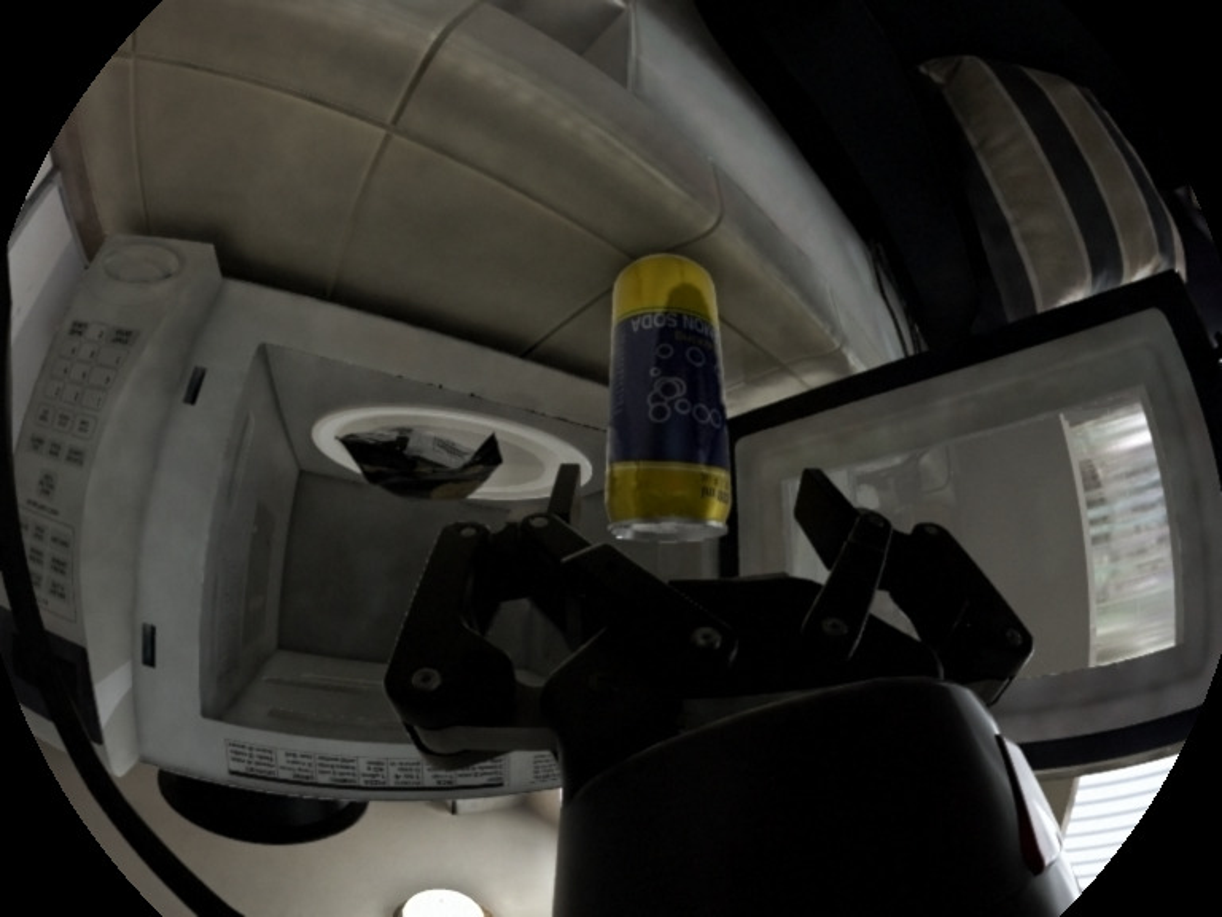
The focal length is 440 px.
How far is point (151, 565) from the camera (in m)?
0.137
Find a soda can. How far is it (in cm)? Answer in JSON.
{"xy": [678, 405], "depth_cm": 18.7}
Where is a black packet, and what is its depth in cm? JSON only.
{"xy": [416, 460], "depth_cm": 27.7}
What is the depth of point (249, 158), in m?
0.131
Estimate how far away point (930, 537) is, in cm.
10.5
